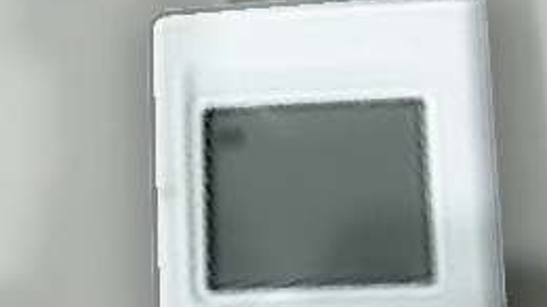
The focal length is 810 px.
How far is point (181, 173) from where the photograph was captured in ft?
0.417

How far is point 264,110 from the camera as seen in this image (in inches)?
4.94

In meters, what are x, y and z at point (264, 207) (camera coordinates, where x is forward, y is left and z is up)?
(0.125, 0.001, -0.008)

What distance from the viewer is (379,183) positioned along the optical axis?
12.3 cm

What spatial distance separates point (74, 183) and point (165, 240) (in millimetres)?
33

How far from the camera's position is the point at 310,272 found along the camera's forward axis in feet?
0.406

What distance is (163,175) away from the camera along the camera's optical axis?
12.7 cm

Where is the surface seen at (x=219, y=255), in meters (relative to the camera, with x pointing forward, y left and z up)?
(0.126, 0.008, -0.015)

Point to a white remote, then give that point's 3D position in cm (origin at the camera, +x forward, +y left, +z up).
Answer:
(381, 179), at (12.3, -1.6, -0.4)

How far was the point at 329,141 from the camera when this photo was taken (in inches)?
4.87

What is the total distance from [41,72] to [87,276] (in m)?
0.038

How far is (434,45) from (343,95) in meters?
0.016

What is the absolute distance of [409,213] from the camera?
0.400 ft

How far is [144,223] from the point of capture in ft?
0.495
